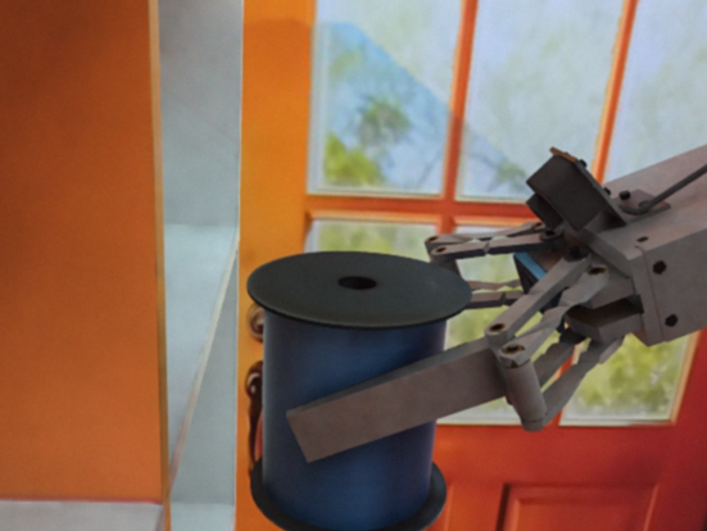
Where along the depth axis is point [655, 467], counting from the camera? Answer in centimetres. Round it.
135cm
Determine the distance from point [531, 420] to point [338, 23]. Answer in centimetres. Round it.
88cm
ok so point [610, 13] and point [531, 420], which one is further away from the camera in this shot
Point [610, 13]
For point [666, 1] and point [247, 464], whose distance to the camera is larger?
Point [247, 464]
